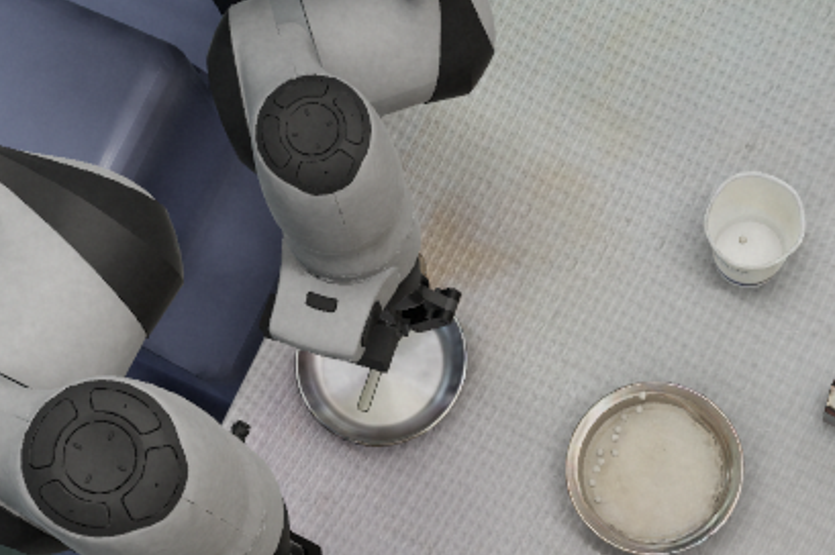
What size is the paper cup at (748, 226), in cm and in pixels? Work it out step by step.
Physical span ≈ 8.6 cm
Opposite edges: (716, 267), (785, 182)
Apparent span = √((785 - 716)² + (267 - 182)²) = 109 px
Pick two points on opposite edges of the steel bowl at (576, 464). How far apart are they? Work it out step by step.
Physical span ≈ 13.5 cm
Opposite edges: (566, 469), (745, 469)
Apparent span = 745 - 566 = 179 px
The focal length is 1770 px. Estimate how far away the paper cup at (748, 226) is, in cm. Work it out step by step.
Distance from the camera = focal length · physical span / apparent span = 1770 · 8.6 / 109 = 139.7 cm
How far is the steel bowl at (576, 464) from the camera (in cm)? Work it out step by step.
Distance from the camera = focal length · physical span / apparent span = 1770 · 13.5 / 179 = 133.5 cm
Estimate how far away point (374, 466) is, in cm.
141.0
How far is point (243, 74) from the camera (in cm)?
109.4
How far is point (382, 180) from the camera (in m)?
1.070
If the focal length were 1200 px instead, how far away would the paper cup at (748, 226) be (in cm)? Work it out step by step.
Distance from the camera = focal length · physical span / apparent span = 1200 · 8.6 / 109 = 94.7 cm
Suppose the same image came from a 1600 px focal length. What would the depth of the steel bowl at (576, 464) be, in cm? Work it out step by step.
Distance from the camera = focal length · physical span / apparent span = 1600 · 13.5 / 179 = 120.7 cm
